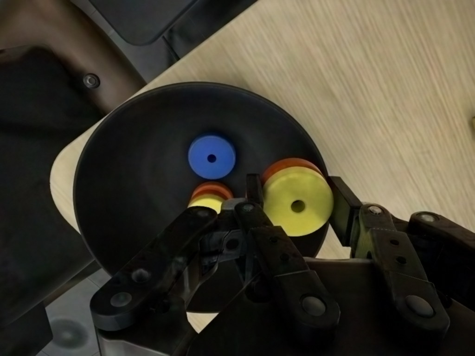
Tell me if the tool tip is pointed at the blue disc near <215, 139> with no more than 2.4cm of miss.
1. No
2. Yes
1.
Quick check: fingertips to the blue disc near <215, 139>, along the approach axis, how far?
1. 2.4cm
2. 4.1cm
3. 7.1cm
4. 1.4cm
3.
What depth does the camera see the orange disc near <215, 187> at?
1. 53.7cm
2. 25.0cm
2.
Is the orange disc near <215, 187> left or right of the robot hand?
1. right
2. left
2.
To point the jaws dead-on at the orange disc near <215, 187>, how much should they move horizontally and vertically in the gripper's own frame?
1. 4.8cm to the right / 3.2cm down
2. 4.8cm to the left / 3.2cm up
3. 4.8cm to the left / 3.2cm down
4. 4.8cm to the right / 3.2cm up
3.
